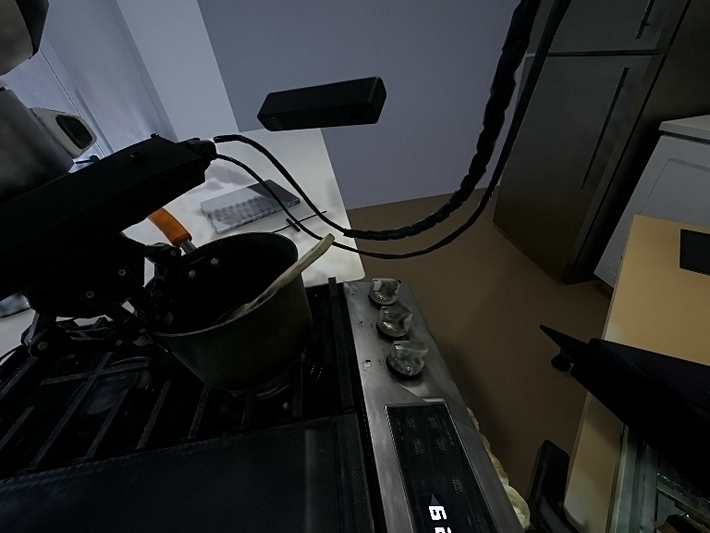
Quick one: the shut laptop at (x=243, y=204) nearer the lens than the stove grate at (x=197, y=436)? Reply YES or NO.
NO
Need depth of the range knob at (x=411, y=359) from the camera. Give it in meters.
around 0.394 m
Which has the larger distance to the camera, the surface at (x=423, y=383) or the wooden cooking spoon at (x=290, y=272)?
the surface at (x=423, y=383)
